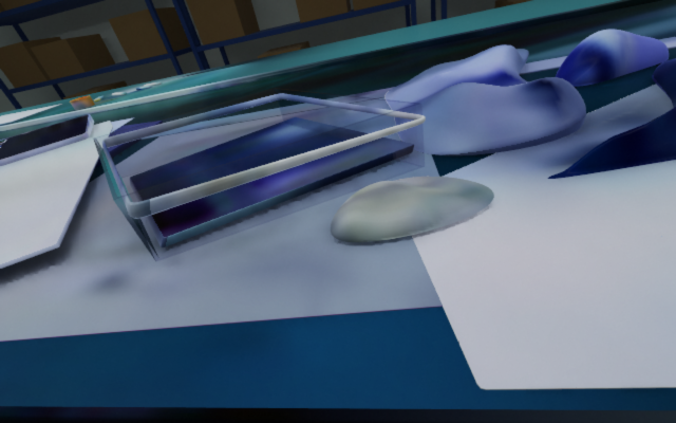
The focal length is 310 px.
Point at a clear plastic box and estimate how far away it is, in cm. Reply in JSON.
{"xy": [376, 130], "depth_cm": 20.8}
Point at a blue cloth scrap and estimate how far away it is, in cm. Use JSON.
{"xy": [625, 49], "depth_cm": 30.8}
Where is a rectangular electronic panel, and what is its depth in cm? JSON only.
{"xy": [80, 127], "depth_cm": 54.2}
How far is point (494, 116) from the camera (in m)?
0.246
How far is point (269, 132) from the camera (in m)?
0.360
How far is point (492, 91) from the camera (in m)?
0.266
